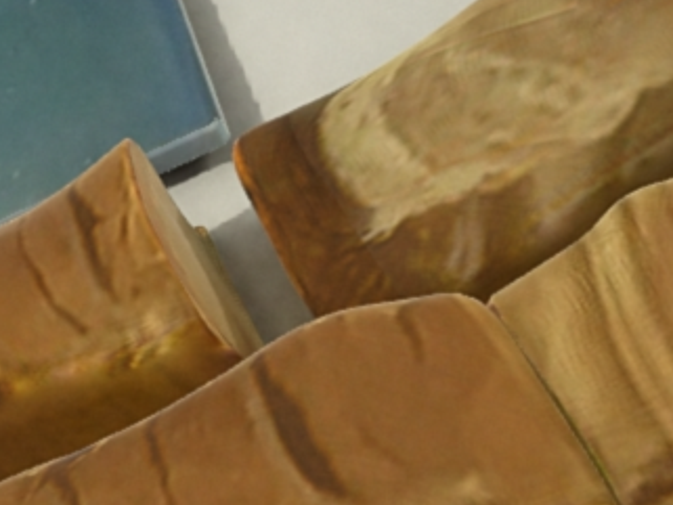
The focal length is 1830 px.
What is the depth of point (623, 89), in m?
0.516
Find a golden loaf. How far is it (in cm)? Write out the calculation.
Location: (284, 179)
Edges: (272, 244), (339, 205)
Apparent span = sqrt((339 - 272)^2 + (244 - 205)^2) = 78 px
True span: about 2.4 cm
Depth = focal length * true span / apparent span = 1830 * 2.4 / 78 = 56.3 cm
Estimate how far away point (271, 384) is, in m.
0.479
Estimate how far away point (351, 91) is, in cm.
59.0
